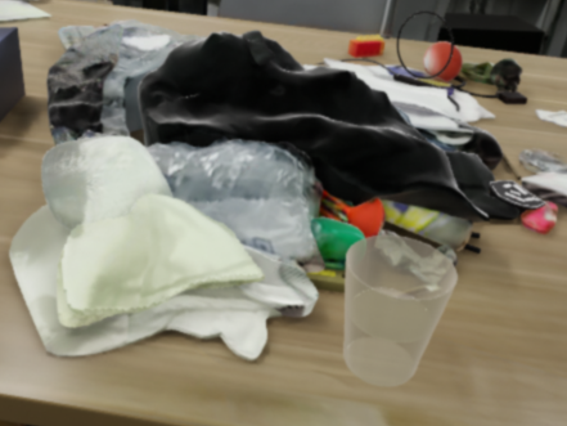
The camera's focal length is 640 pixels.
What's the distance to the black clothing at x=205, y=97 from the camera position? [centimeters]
79.2

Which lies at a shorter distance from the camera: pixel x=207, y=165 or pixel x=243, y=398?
pixel x=243, y=398

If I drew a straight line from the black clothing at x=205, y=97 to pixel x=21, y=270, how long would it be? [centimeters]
31.0

